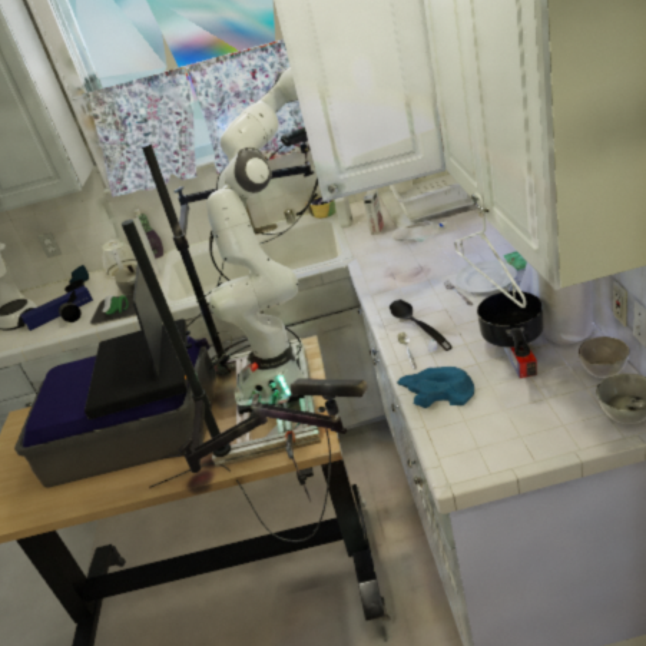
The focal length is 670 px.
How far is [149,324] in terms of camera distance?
1931 mm

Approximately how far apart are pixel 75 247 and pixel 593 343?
2.378 metres

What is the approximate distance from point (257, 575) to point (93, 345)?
1140mm

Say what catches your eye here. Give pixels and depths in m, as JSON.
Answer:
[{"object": "black saucepan", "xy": [509, 321], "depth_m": 2.027}, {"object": "blue towel", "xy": [450, 378], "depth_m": 1.886}]

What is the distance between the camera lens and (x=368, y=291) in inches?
97.90

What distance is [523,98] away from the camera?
48.75 inches

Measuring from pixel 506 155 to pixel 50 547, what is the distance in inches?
76.61

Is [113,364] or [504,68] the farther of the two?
[113,364]

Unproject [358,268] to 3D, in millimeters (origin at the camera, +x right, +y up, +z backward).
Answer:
(142, 215, -2658)

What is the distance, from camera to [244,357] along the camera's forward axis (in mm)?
2285

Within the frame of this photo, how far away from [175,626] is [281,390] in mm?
1171

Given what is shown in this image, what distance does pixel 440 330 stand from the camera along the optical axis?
2.170 metres

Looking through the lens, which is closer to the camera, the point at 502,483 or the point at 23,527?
the point at 502,483

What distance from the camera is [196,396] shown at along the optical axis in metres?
1.777

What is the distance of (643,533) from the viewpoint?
5.825 ft

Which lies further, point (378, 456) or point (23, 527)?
point (378, 456)

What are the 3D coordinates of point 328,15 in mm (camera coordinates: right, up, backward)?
(15, 806, -1770)

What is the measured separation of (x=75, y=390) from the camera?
79.98 inches
